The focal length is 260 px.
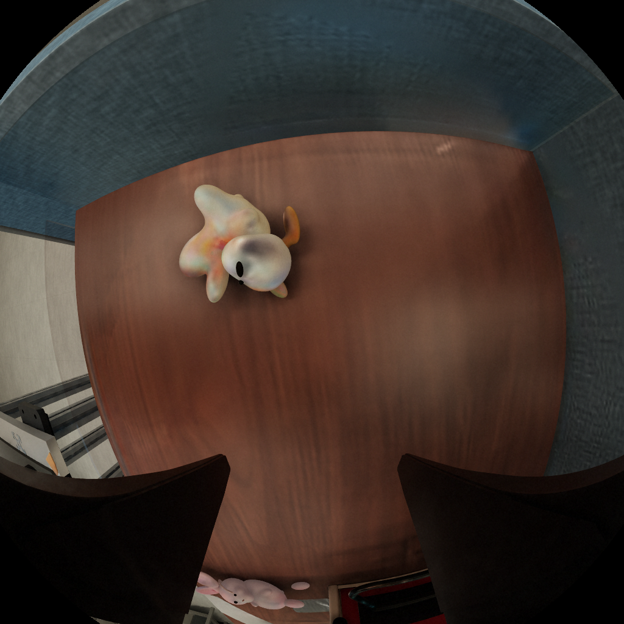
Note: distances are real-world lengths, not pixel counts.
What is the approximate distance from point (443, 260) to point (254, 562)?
11.67 inches

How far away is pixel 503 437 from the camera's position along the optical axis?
0.149 meters

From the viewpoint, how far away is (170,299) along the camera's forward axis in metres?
0.147

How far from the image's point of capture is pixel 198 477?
0.068 m

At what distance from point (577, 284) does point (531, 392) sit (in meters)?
0.095

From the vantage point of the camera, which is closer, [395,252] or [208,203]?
[208,203]

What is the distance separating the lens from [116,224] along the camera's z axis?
0.145 metres

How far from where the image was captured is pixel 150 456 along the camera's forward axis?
0.153 meters

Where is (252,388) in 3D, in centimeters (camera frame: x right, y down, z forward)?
(-3.6, 4.6, 14.9)

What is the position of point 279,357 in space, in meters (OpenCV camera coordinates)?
(-0.019, 0.026, 0.147)

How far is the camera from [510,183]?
140 mm

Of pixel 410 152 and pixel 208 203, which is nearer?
pixel 208 203

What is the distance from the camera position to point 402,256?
0.472ft

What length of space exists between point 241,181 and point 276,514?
23.3 centimetres

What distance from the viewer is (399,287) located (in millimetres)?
145

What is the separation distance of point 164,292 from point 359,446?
15.8cm
